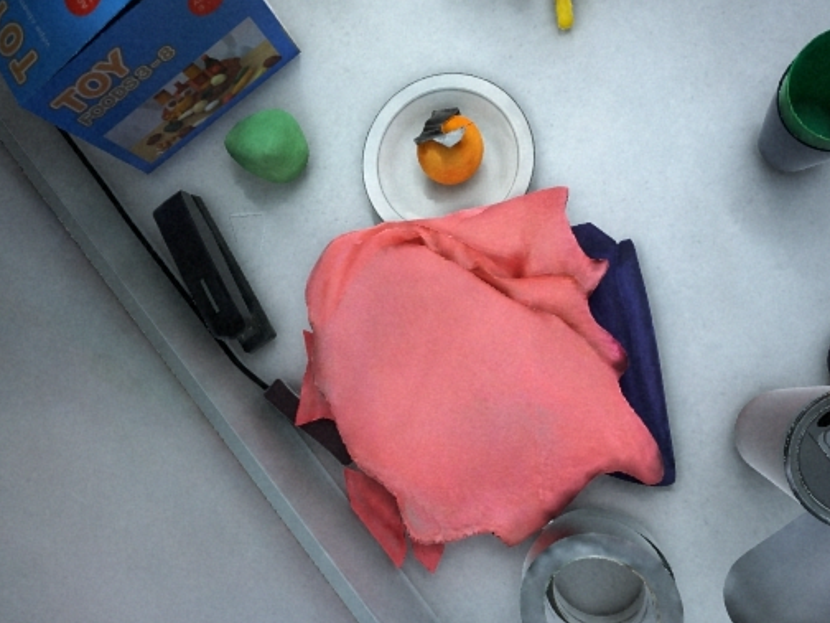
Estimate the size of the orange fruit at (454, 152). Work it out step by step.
Real size ≈ 6.0 cm
Edges: (424, 123), (474, 172)
Size in pixels = √((474 − 424)² + (172 − 123)²) = 70 px
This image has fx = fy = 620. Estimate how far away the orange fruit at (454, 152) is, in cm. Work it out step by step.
Depth = focal length × real size ÷ size in pixels = 620 × 6.0 ÷ 70 = 53.1 cm
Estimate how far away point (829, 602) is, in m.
0.639
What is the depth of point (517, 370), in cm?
50.4
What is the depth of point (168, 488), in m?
0.411
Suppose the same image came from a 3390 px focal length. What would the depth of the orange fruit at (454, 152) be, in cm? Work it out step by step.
Depth = focal length × real size ÷ size in pixels = 3390 × 6.0 ÷ 70 = 290.6 cm
